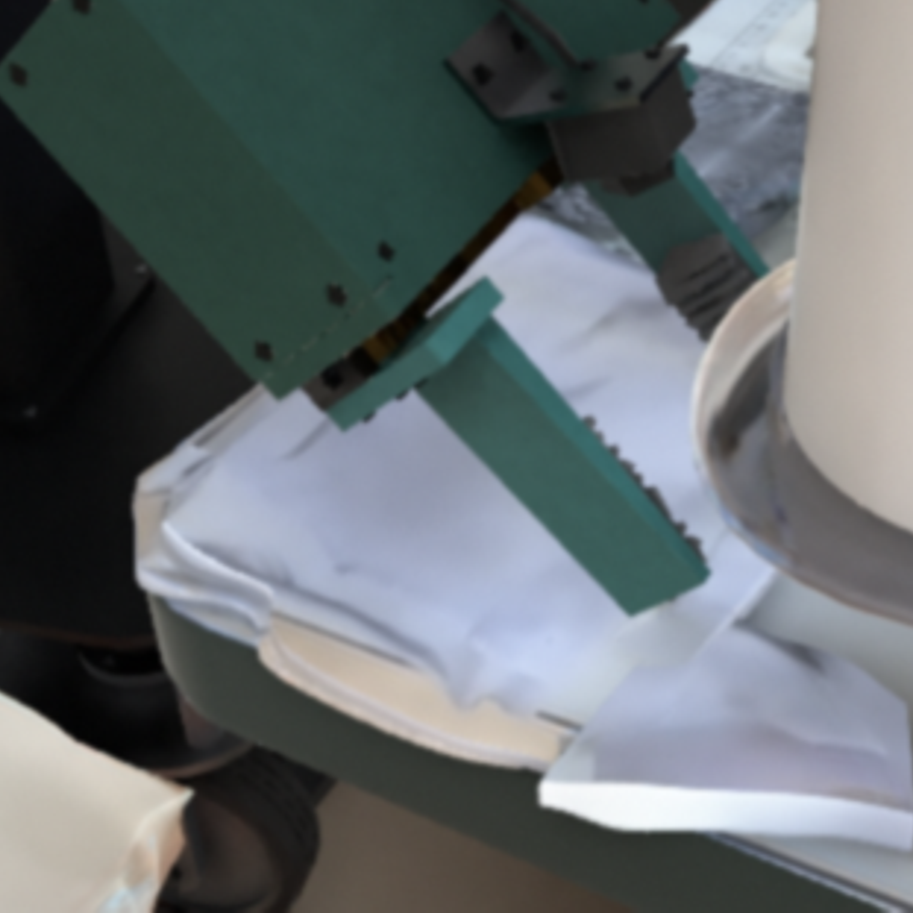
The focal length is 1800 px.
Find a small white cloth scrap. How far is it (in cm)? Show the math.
Location: (717, 732)
Edges: (590, 716), (909, 740)
Apparent size = sqrt((909 - 590)^2 + (740 - 716)^2) = 320 px
Physical size: about 7.5 cm
Depth = focal length * physical size / apparent size = 1800 * 7.5 / 320 = 42.2 cm
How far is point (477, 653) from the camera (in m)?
0.452
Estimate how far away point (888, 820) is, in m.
0.401
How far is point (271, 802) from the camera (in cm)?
115.2
